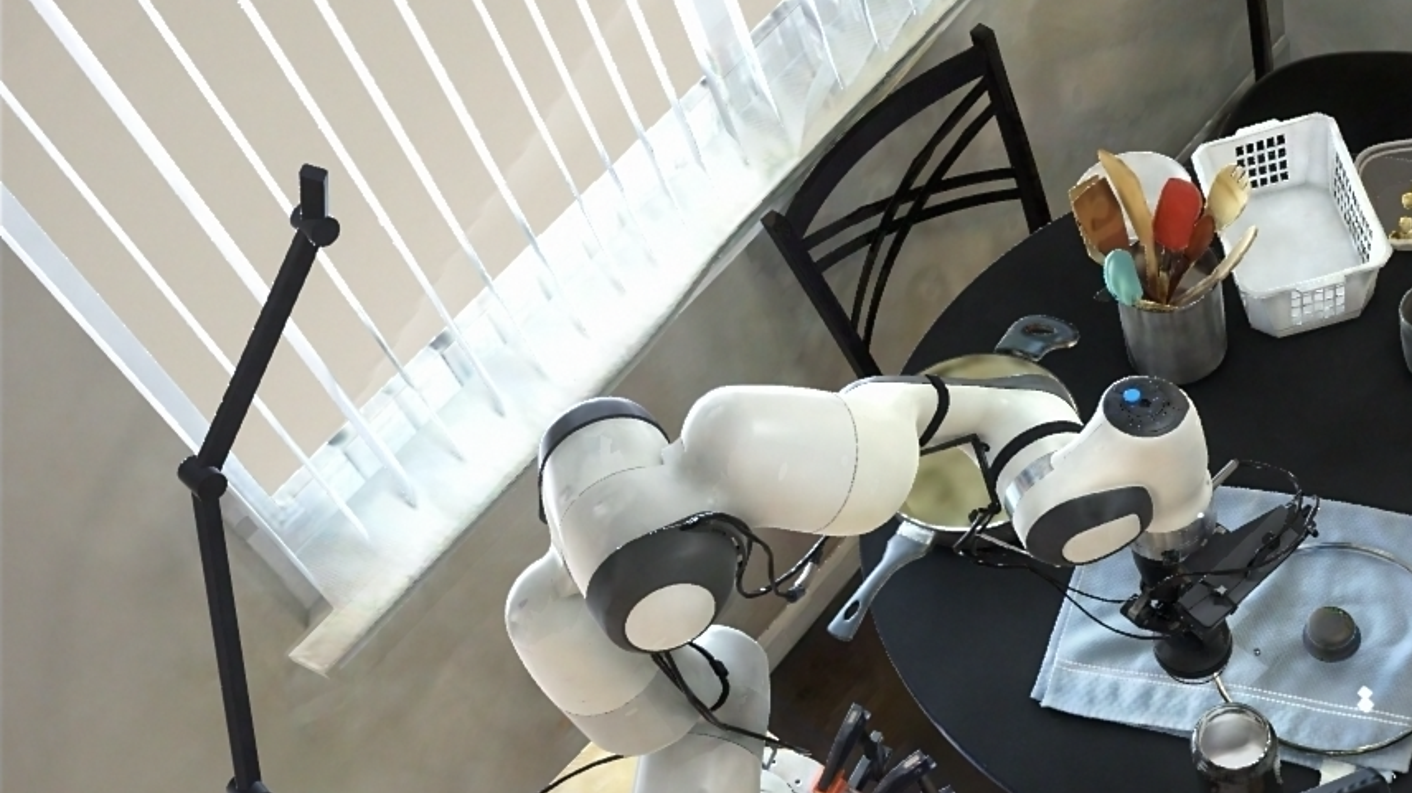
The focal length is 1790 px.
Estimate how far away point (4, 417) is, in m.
1.78
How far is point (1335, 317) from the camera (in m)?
2.28
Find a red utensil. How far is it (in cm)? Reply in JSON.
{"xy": [1180, 220], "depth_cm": 221.4}
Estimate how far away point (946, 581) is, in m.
2.21
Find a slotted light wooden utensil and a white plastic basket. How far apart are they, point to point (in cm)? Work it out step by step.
Slotted light wooden utensil: at (1231, 198), depth ≈ 216.9 cm
White plastic basket: at (1308, 262), depth ≈ 235.8 cm
Difference in the image plane ≈ 15.5 cm
Depth difference = 235.8 - 216.9 = 18.9 cm
Distance = sqrt(difference in the image plane^2 + depth difference^2) = sqrt(15.5^2 + 18.9^2) = 24.4 cm
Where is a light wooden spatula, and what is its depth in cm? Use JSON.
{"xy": [1132, 206], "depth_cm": 222.7}
